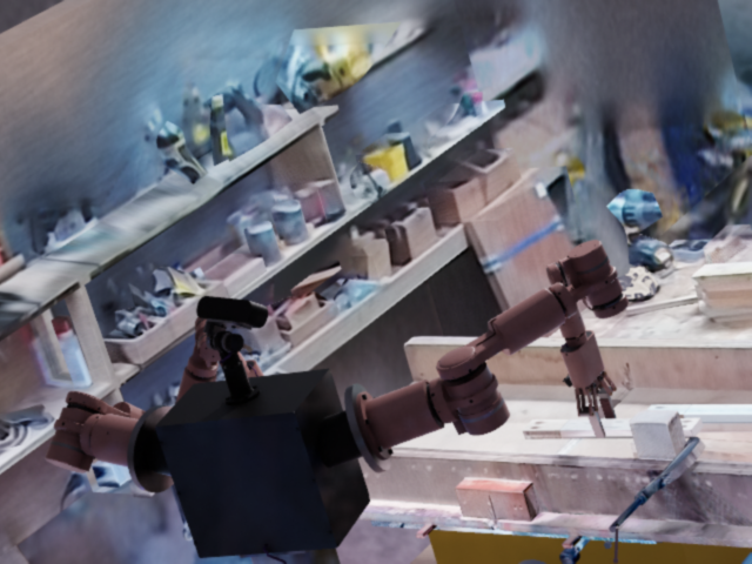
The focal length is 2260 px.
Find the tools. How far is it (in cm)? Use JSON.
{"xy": [256, 129], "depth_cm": 601.0}
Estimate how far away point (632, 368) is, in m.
4.78
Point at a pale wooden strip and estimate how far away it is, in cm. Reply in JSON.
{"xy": [585, 430], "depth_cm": 445.3}
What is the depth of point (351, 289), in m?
6.28
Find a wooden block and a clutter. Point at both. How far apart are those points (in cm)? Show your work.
Wooden block: at (658, 431), depth ≈ 419.6 cm
Clutter: at (364, 174), depth ≈ 625.6 cm
Gap in the image plane ≈ 75.4 cm
Depth gap = 625.6 - 419.6 = 206.0 cm
Straight-line distance = √(gap in the image plane² + depth gap²) = √(75.4² + 206.0²) = 219.4 cm
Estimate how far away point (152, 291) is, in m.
5.72
